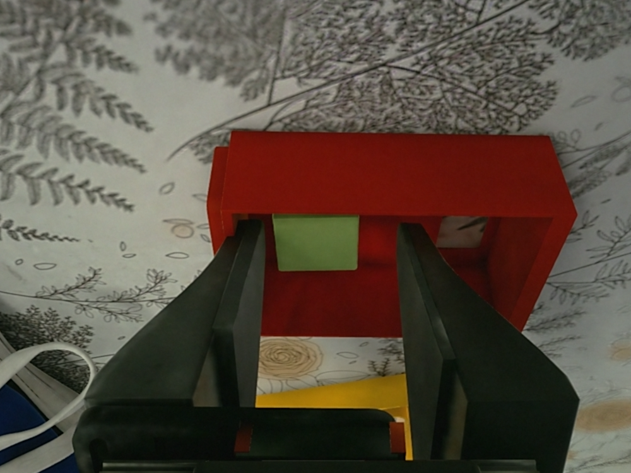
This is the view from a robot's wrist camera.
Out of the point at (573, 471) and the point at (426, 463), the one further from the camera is the point at (573, 471).
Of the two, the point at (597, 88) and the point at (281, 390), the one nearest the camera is the point at (597, 88).
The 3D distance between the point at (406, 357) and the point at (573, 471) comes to 28 cm.
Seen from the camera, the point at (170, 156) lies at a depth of 20 cm.
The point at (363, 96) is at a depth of 19 cm.
